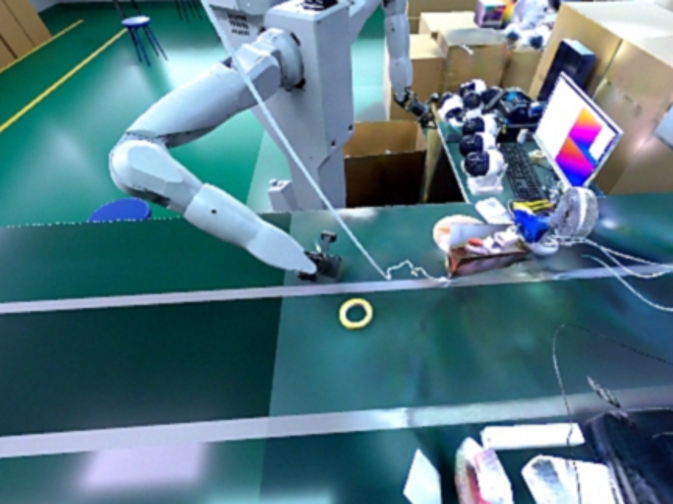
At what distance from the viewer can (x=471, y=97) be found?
1883 millimetres

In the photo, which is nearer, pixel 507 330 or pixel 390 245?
pixel 507 330

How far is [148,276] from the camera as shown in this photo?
1.229 metres

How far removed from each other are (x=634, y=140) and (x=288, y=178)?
2206 millimetres

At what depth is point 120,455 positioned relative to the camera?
85.7 cm

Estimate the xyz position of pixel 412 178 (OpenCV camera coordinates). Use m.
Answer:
(0.464, -0.438, 1.916)

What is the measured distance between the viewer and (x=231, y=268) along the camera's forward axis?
122.0 cm

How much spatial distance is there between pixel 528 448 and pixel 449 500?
0.773 ft

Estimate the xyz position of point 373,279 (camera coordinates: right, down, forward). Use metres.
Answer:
(0.137, 0.097, 1.133)

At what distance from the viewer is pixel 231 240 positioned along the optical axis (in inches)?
31.96

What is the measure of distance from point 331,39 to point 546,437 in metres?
1.198

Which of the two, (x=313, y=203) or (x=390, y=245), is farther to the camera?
(x=313, y=203)

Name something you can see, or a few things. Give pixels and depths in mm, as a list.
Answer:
- blue cloth (538, 231): 1075 mm
- black keyboard (527, 182): 1374 mm
- monitor (566, 150): 1248 mm
- open box (458, 265): 1029 mm

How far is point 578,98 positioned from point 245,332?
1.479m

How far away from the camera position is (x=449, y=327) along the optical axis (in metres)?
0.991

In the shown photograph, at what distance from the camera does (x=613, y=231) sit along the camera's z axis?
1181 mm

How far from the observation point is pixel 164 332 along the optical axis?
42.40 inches
